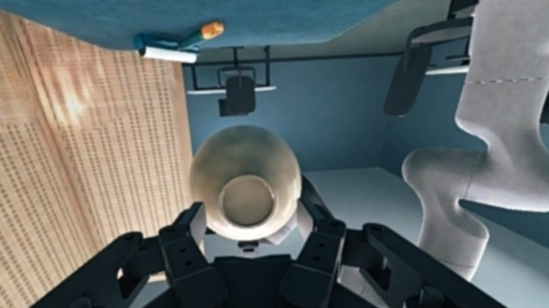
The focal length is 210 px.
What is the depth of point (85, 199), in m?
0.87
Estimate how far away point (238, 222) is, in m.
0.18
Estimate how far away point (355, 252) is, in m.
0.10
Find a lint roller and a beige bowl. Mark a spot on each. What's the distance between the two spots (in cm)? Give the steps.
Lint roller: pixel (161, 45), depth ≈ 53.0 cm
Beige bowl: pixel (227, 171), depth ≈ 17.0 cm
Difference in the image plane ≈ 38.1 cm
Depth difference = 53.0 − 17.0 = 36.0 cm
Straight-line distance = √(difference in the image plane² + depth difference²) = √(38.1² + 36.0²) = 52.4 cm
